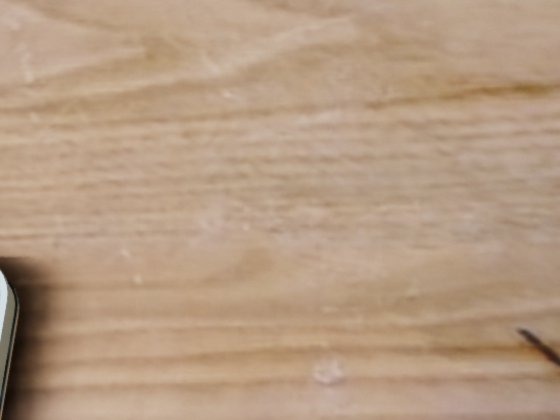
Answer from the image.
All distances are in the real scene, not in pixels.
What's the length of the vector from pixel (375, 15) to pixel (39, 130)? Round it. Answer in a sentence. The direct distance between pixel (375, 15) and pixel (39, 130) works out to 10 cm.
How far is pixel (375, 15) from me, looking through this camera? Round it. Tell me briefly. Along the camera's viewing axis, pixel (375, 15) is 31 cm out.
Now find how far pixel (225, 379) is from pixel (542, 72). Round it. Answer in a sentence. A straight line from pixel (542, 72) to pixel (225, 379) would be 12 cm long.
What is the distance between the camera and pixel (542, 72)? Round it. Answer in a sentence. Seen from the camera, pixel (542, 72) lies at a depth of 30 cm.
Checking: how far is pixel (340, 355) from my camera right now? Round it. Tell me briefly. Pixel (340, 355) has a depth from the camera of 28 cm.
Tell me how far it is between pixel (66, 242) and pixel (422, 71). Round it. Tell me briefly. The estimated distance from pixel (422, 71) to pixel (66, 242) is 11 cm.
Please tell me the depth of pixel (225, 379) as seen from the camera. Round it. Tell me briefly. Pixel (225, 379) appears at a camera distance of 28 cm.
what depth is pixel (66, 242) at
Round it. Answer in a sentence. The distance between the camera and pixel (66, 242) comes out to 30 cm.
